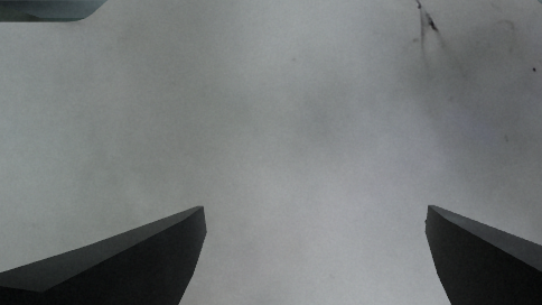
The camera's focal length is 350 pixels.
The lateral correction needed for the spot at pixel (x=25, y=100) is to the left.
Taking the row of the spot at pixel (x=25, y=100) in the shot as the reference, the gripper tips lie below it.
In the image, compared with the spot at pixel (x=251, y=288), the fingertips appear higher.
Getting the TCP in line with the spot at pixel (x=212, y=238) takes 6.7 centimeters to the left and 6.2 centimeters down.
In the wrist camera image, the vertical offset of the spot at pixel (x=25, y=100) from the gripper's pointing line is 2.1 centimeters up.
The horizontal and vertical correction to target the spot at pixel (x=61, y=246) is 15.6 centimeters to the left and 6.1 centimeters down.
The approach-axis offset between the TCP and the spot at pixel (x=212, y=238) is 9.9 centimeters.
